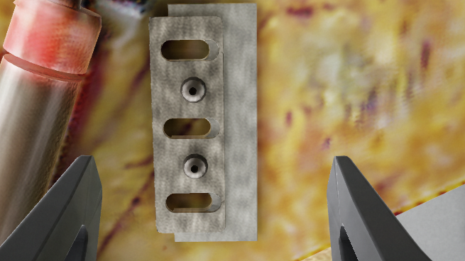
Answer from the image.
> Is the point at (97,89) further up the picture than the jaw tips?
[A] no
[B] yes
B
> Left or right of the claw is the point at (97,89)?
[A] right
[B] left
B
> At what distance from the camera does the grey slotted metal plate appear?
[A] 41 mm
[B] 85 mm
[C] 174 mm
C
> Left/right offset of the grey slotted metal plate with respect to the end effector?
3 mm left
